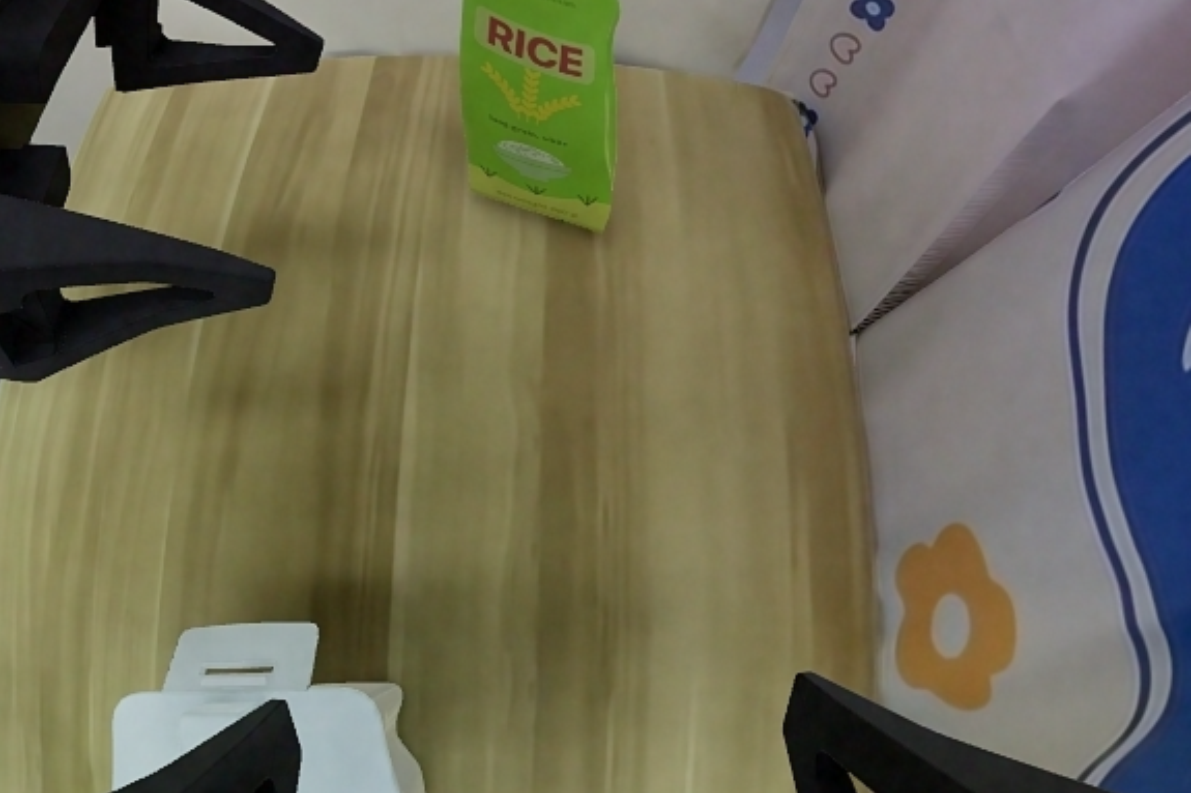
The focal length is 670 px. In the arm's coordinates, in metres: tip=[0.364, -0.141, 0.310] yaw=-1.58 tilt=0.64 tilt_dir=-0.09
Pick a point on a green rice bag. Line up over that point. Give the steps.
Green rice bag: at (560, 44)
Spot straight below the gripper: (504, 668)
Offset right in the image ≈ 0.026 m
Offset up in the image ≈ 0.272 m
Image right, in the arm's axes = (cos(yaw), sin(yaw)) = (cos(-1.58), sin(-1.58)) = (-0.009, -1.000)
Image up, in the arm's axes = (-sin(yaw), cos(yaw)) = (1.000, -0.009)
Move = offset right × image right + offset up × image up = 0.026 × (-0.009, -1.000) + 0.272 × (1.000, -0.009) = (0.272, -0.028) m
Goal = tip + move = (0.364, -0.141) + (0.272, -0.028) = (0.636, -0.169) m
Distance to move = √(0.272² + (-0.028)²) = 0.273 m
Lined up to begin with (within 0.02 m)? 0.273 ≥ 0.02, so no
